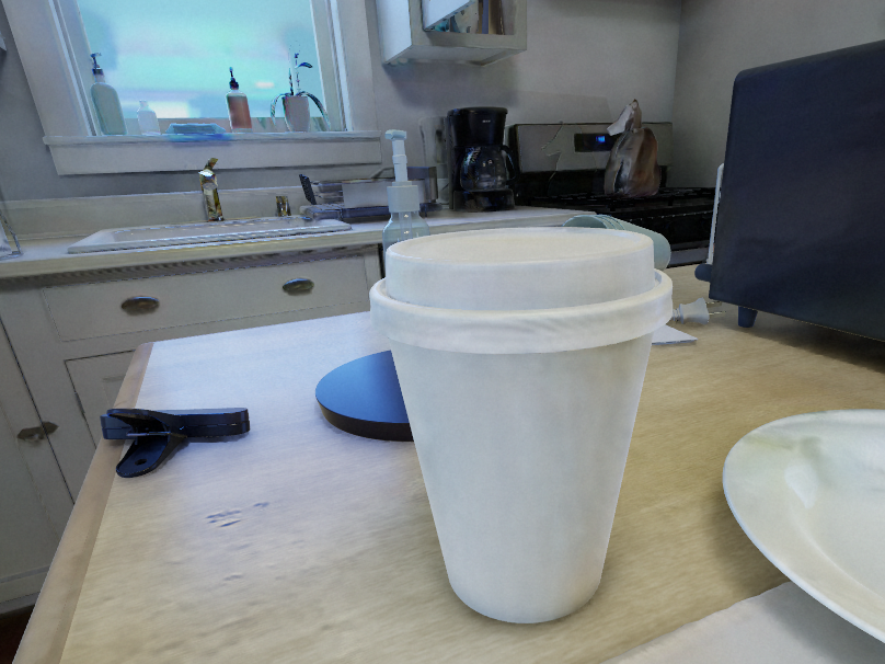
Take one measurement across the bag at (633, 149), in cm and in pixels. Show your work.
Actual span ≈ 28.9 cm
Endpoints: (633, 101), (633, 197)
Span in the image = 197 - 101 = 96 px
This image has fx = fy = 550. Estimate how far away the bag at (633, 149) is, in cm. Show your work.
Distance from the camera = focal length × actual span / span in the image = 550 × 28.9 / 96 = 165.6 cm
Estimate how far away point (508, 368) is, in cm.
13.6
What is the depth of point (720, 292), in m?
0.493
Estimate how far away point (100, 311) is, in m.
1.245
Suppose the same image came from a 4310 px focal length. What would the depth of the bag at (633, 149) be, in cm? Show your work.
Distance from the camera = focal length × actual span / span in the image = 4310 × 28.9 / 96 = 1297.5 cm
